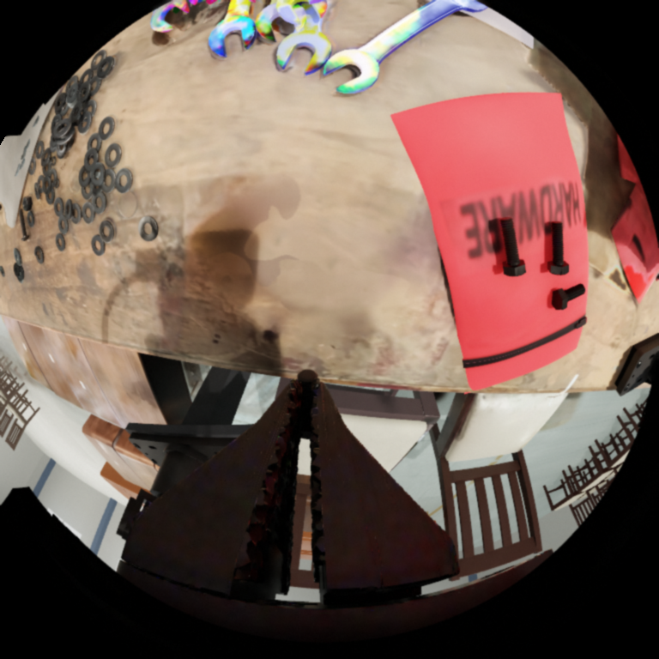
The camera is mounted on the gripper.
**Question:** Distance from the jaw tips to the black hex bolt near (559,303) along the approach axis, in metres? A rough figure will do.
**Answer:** 0.04

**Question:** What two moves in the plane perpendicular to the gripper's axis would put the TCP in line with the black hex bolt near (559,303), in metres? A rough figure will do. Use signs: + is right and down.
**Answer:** [0.15, -0.03]

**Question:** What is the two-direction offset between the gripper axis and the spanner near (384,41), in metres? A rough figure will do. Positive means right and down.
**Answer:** [0.03, -0.15]

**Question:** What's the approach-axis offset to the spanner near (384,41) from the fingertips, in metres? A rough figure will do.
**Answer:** 0.05

